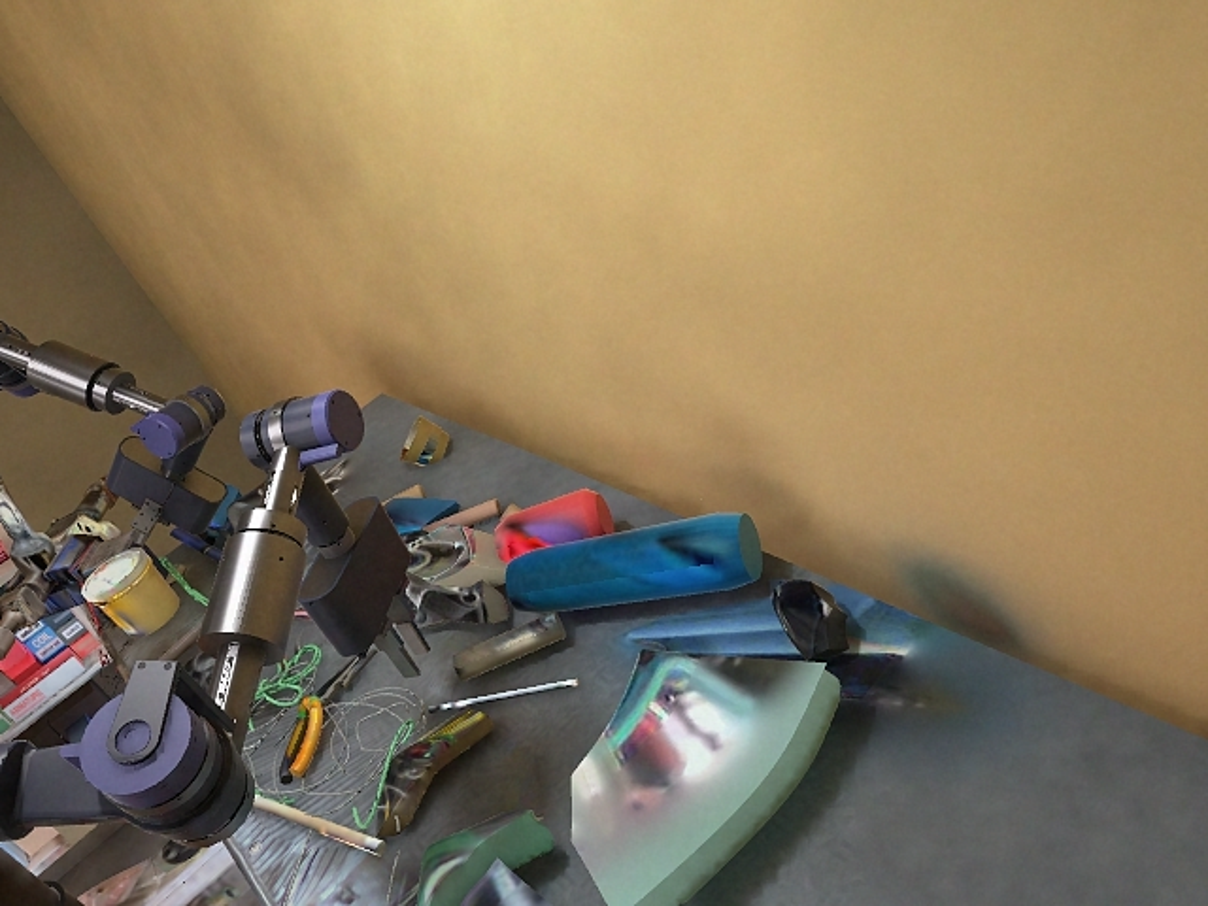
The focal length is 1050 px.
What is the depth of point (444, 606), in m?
1.358
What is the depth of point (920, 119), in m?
0.722
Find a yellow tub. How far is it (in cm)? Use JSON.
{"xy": [134, 610], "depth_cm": 165.4}
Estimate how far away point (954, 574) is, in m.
1.053
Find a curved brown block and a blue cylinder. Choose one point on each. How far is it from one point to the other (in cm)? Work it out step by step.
Curved brown block: pixel (431, 750), depth ≈ 116.8 cm
Blue cylinder: pixel (727, 552), depth ≈ 114.8 cm
Offset in the image plane ≈ 39.6 cm
Depth offset = 116.8 − 114.8 = 2.0 cm
Straight-line distance = √(offset in the image plane² + depth offset²) = √(39.6² + 2.0²) = 39.7 cm
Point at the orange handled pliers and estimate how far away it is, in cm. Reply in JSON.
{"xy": [304, 729], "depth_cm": 130.8}
